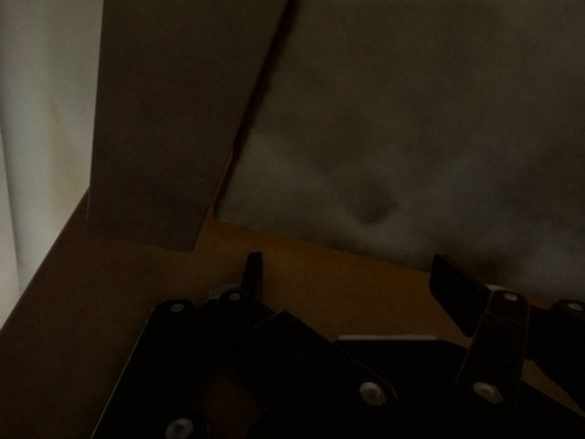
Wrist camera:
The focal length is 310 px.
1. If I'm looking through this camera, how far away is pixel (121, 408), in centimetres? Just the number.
6.7
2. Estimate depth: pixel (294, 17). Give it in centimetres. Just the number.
9.8
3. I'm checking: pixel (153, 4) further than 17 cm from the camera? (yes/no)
No
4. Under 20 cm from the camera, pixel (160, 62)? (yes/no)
Yes
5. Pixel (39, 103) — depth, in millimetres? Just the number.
759
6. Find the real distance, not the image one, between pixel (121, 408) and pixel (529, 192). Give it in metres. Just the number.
0.197
